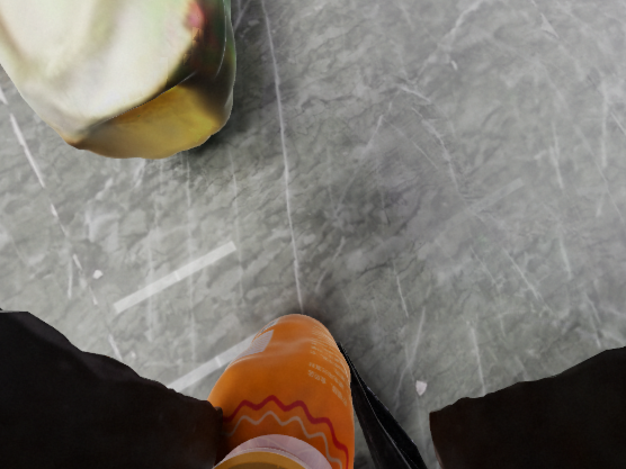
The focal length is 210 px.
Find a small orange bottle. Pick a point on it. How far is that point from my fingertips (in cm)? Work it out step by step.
Where the fingertips would meet: pixel (320, 398), depth ≈ 6.7 cm
Small orange bottle: pixel (270, 420), depth ≈ 6.5 cm
Forward = object depth − fingertip depth = 6.5 − 6.7 = -0.2 cm
Right of the fingertips ≈ -1.5 cm
Down from the fingertips ≈ 0.4 cm
Total distance = √(forward² + right² + down²) = √((-0.2)² + (-1.5)² + 0.4²) = 1.6 cm
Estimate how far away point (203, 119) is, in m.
0.116
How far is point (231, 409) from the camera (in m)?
0.069
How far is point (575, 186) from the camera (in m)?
0.179
